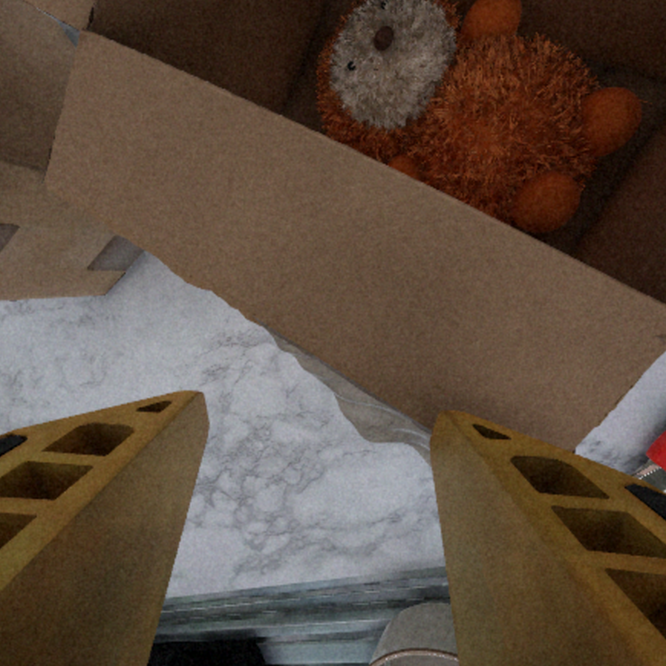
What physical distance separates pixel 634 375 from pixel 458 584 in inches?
2.95

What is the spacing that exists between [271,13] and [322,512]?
0.372 meters

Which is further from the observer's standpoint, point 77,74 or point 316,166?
point 77,74

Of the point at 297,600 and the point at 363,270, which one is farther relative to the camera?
the point at 297,600

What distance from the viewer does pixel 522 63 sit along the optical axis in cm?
18.2

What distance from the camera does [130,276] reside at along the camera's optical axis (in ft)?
1.167

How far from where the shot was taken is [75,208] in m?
0.245

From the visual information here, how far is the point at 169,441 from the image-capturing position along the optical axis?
0.226ft

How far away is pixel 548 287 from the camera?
108mm

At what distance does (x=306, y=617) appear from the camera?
360mm

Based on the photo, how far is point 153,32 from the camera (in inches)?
6.54

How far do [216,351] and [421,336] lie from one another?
259mm

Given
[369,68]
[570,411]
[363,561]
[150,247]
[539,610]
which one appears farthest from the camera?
[363,561]

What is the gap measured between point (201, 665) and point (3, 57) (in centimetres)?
56.1

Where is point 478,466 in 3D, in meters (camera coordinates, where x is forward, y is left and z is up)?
(0.068, -0.025, -0.024)

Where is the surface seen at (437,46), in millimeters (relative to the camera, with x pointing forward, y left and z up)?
(189, -51, 144)

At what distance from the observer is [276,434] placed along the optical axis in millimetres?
332
